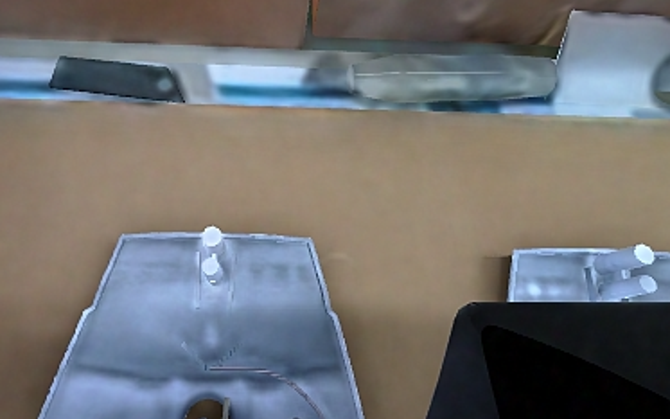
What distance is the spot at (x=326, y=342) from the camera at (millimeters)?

146 mm.

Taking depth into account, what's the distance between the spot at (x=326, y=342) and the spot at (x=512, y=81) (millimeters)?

125 mm.

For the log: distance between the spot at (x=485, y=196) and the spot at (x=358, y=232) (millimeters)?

52 mm.

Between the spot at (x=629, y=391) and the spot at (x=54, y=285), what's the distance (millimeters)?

165 mm.

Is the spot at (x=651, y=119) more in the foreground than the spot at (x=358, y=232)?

No.

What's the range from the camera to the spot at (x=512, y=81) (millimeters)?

188 mm.

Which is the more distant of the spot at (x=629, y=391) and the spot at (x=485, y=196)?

The spot at (x=485, y=196).

